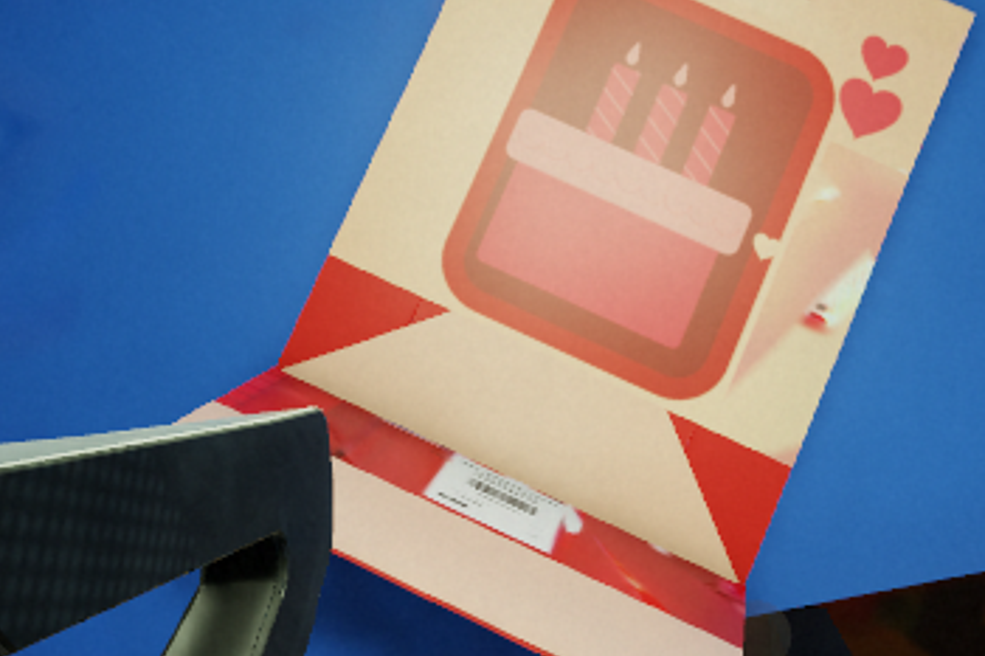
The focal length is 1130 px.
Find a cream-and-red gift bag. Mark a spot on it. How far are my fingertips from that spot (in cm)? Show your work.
Where the fingertips would meet: at (727, 462), depth ≈ 10.9 cm
Cream-and-red gift bag: at (488, 361), depth ≈ 42.9 cm
Ahead = object depth - fingertip depth = 42.9 - 10.9 = 32.0 cm
Right of the fingertips ≈ -7.0 cm
Down from the fingertips ≈ 3.5 cm
Distance = sqrt(ahead^2 + right^2 + down^2) = sqrt(32.0^2 + (-7.0)^2 + 3.5^2) = 32.9 cm
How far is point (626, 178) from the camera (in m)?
0.433
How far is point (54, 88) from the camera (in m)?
0.437
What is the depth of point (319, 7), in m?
0.440
